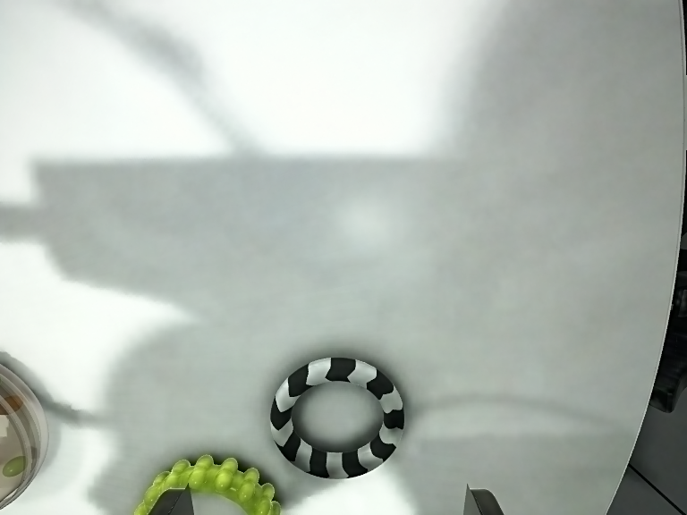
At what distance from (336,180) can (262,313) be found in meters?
0.07

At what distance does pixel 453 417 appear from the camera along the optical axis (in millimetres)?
120

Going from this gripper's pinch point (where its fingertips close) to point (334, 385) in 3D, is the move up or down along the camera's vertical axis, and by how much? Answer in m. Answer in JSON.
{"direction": "up", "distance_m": 0.017}

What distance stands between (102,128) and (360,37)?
0.333 ft

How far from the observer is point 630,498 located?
839 millimetres

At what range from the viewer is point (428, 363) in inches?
4.51

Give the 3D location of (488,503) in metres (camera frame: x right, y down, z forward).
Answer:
(0.041, 0.070, 0.071)

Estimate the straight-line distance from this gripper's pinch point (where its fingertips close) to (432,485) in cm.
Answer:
7.4

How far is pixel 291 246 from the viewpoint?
4.07 inches

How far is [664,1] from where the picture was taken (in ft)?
0.29

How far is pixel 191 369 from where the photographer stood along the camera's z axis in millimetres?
114

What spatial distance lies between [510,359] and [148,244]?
0.17m

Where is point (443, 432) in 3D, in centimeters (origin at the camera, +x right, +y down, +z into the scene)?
(4.9, 8.5, 12.2)

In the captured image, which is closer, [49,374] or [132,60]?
[132,60]

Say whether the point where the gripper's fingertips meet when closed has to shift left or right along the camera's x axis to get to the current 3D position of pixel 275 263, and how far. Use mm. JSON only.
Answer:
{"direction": "left", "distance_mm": 24}

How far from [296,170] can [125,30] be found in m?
0.07

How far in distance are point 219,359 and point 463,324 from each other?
111 millimetres

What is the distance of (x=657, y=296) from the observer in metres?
0.11

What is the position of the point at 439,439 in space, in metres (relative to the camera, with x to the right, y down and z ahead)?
(0.047, 0.090, 0.123)

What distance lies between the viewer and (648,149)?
0.10 meters

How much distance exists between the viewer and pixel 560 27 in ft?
0.29

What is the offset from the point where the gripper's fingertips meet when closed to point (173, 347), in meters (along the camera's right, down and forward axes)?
(-0.071, -0.037, 0.020)

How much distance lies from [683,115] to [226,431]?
0.765 feet

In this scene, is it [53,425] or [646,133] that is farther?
[53,425]
